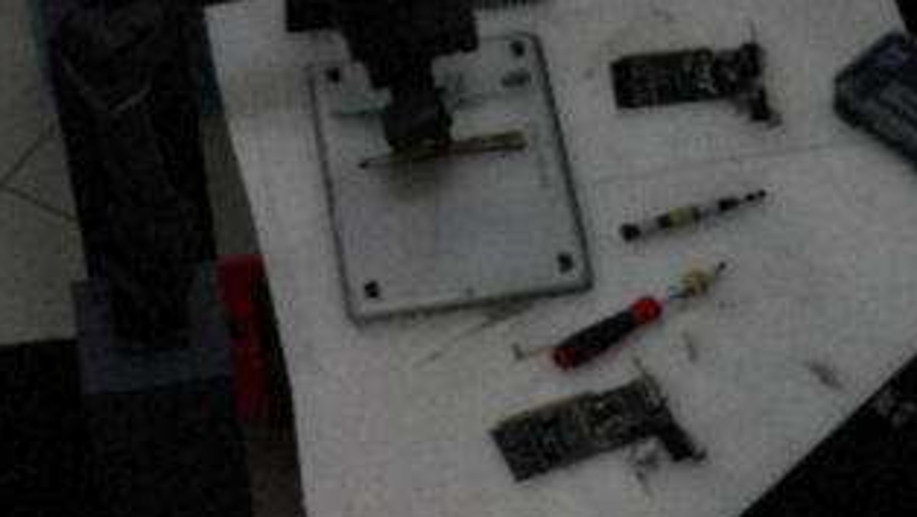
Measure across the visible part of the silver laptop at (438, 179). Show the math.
Actual span ≈ 22.9 cm
Opposite edges: (327, 198), (565, 158)
Apparent span = √((565 - 327)² + (198 - 158)²) = 241 px
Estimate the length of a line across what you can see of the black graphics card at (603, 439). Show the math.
Actual span ≈ 15.4 cm
Opposite edges: (517, 479), (668, 409)
Apparent span = √((668 - 517)² + (479 - 409)²) = 166 px
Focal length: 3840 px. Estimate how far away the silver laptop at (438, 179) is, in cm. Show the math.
Distance from the camera = focal length × actual span / apparent span = 3840 × 22.9 / 241 = 364.9 cm
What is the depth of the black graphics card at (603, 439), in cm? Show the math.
Distance from the camera = focal length × actual span / apparent span = 3840 × 15.4 / 166 = 356.2 cm
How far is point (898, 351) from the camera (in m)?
3.468
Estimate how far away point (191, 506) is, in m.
3.668
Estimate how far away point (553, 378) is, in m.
3.484
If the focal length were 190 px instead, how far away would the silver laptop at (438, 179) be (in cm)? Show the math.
Distance from the camera = focal length × actual span / apparent span = 190 × 22.9 / 241 = 18.1 cm
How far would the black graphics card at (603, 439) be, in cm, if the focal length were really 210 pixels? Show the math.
Distance from the camera = focal length × actual span / apparent span = 210 × 15.4 / 166 = 19.5 cm
